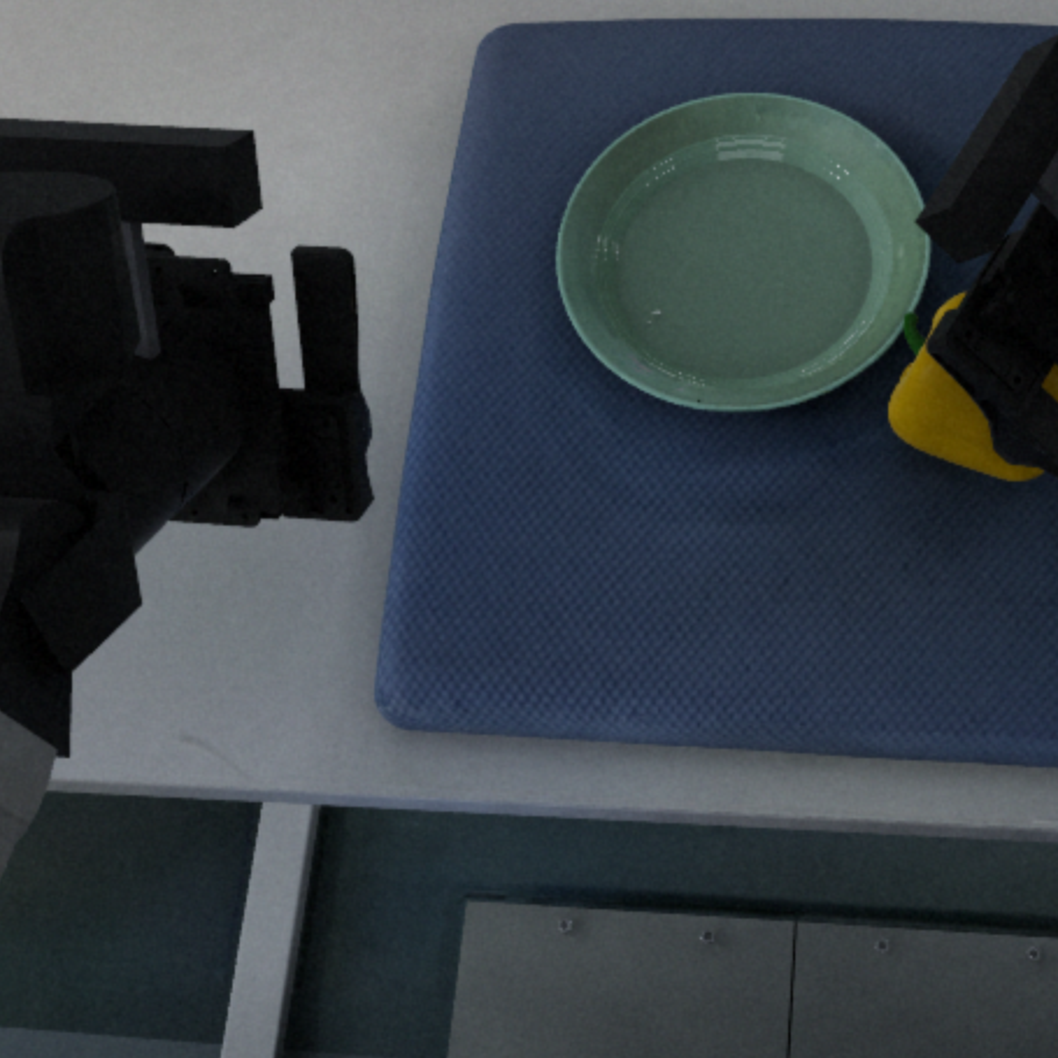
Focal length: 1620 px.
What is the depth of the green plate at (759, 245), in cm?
86.8
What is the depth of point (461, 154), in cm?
94.1
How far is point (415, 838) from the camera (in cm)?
176.5
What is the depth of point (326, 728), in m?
0.872
